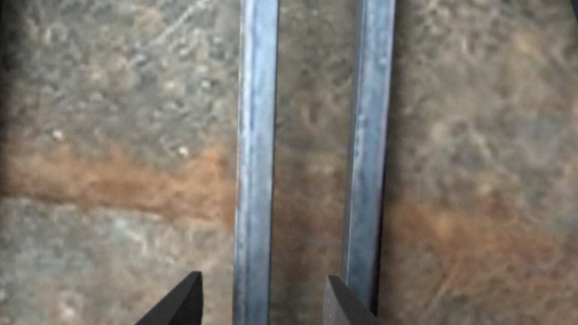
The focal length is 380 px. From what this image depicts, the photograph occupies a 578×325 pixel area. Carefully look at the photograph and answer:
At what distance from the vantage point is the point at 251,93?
106 mm

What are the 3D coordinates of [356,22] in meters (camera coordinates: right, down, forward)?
(0.023, -0.049, 0.131)

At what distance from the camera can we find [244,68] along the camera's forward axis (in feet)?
0.345

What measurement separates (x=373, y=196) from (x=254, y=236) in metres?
0.041

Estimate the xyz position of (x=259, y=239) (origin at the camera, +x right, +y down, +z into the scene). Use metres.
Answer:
(-0.009, 0.022, 0.111)

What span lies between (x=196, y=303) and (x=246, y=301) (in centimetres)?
1.7

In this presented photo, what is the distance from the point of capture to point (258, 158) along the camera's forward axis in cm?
10.8

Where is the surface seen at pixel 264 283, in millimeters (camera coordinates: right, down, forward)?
(-7, 35, 113)

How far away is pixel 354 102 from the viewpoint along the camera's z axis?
12.7 cm

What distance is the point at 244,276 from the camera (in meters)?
0.113

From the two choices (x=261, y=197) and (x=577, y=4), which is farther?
(x=577, y=4)

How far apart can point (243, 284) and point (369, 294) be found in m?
0.041

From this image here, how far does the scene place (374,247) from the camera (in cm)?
12.4

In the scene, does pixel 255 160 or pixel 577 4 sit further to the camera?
pixel 577 4

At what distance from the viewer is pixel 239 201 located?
110mm

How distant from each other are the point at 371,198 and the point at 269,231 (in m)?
0.036

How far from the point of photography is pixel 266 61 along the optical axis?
0.345ft

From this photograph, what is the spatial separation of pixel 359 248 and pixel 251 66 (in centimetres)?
6.7

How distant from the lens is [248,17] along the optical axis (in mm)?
104
